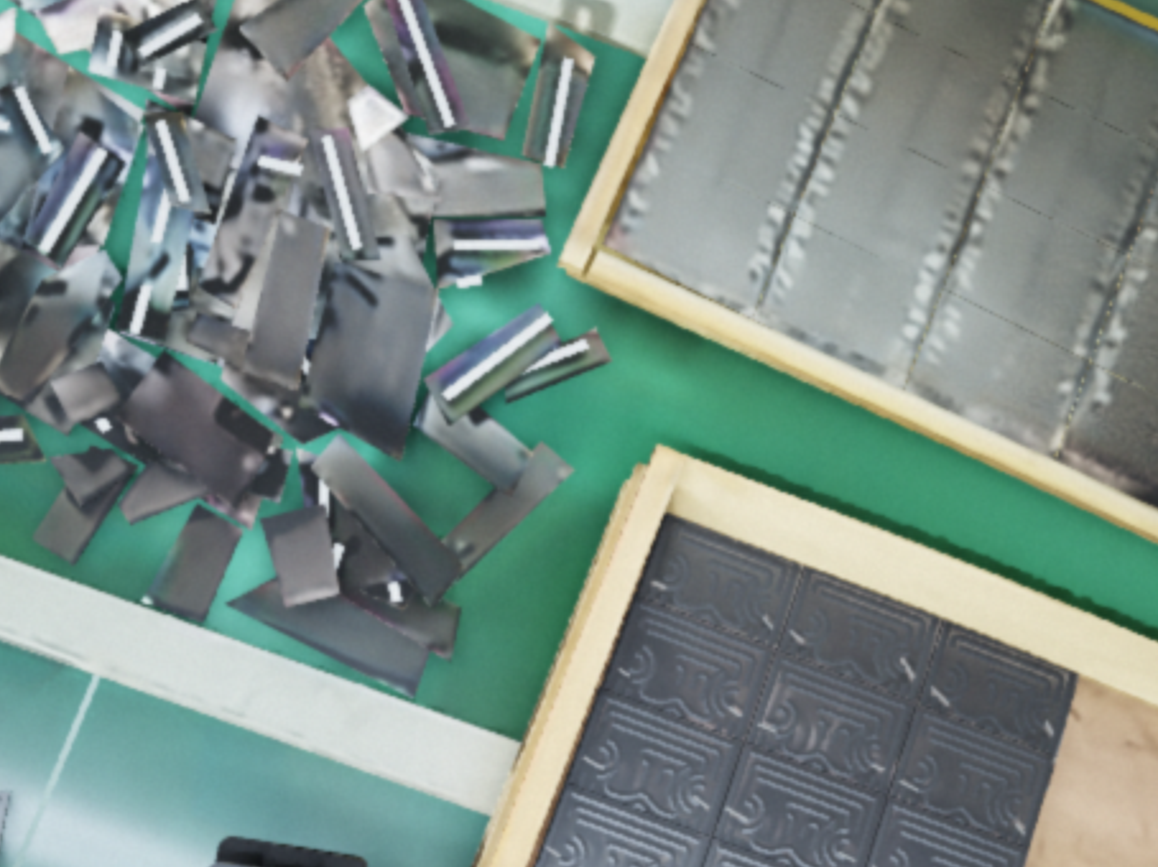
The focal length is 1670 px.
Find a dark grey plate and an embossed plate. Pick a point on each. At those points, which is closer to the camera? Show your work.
Dark grey plate: pixel (309, 26), depth ~ 97.4 cm
Embossed plate: pixel (827, 817), depth ~ 86.0 cm
Comparison: 86.0 < 97.4
Closer to the camera: embossed plate
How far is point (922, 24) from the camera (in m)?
0.994
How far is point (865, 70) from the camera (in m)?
0.986
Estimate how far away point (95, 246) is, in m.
0.939
